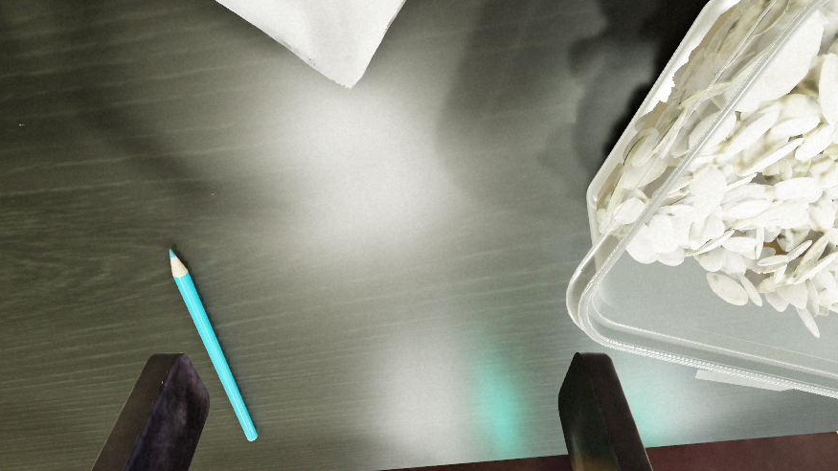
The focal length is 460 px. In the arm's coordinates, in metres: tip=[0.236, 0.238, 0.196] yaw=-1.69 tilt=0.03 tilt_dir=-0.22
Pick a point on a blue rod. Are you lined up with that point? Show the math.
Blue rod: at (237, 407)
Where the gripper would land: (396, 146)
Gap right in the picture: about -0.110 m
Gap up in the picture: about -0.182 m
Picture right, in the arm's axes = (cos(yaw), sin(yaw)) = (cos(-1.69), sin(-1.69)) = (-0.119, -0.993)
Picture up, in the arm's axes = (-sin(yaw), cos(yaw)) = (0.993, -0.119)
Move = gap right * picture right + gap up * picture up = -0.110 * (-0.119, -0.993) + (-0.182) * (0.993, -0.119) = (-0.168, 0.131) m
Target = tip + move = (0.236, 0.238) + (-0.168, 0.131) = (0.068, 0.369) m
Distance to move = sqrt((-0.168)^2 + 0.131^2) = 0.213 m
Lined up (within 0.02 m)? 0.213 >= 0.02, so no
